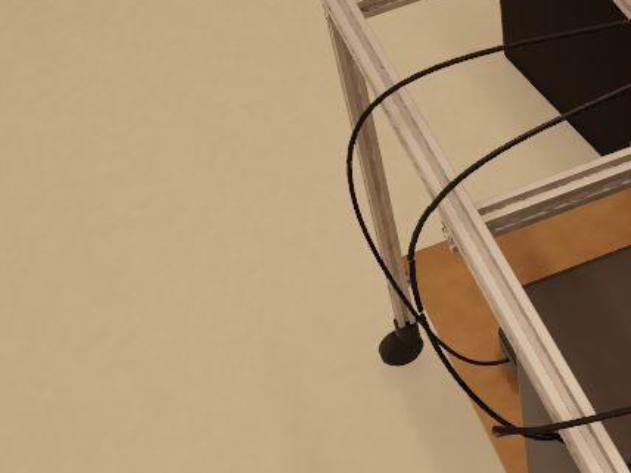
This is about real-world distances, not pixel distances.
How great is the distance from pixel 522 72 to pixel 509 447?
0.751 metres

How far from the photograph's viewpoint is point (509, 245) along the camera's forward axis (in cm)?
118.4

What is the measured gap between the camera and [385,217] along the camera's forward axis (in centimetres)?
113.4

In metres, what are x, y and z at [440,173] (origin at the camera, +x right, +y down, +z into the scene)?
(0.087, -0.044, 0.762)

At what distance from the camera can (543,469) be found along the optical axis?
2.863 ft

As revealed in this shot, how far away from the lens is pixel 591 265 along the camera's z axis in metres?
0.765

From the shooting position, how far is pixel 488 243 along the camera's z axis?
703mm

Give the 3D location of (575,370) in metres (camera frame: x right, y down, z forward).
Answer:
(0.171, 0.088, 0.711)

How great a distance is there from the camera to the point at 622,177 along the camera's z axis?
753 millimetres

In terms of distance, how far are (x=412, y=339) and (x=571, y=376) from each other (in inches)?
25.68

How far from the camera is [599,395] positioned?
69.5 cm

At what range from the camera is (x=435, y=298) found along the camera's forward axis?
3.793 ft

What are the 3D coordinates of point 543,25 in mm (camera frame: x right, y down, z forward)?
(309, -286, 1477)

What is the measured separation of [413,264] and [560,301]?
0.115m

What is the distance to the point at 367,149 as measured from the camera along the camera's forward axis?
1062 millimetres

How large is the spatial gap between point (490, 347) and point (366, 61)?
379 millimetres
